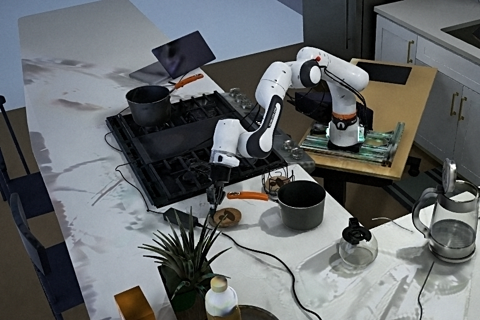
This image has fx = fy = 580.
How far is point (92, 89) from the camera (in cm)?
302.1
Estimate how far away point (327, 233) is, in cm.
201.0
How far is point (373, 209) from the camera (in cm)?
359.4
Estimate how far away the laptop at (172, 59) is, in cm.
314.6
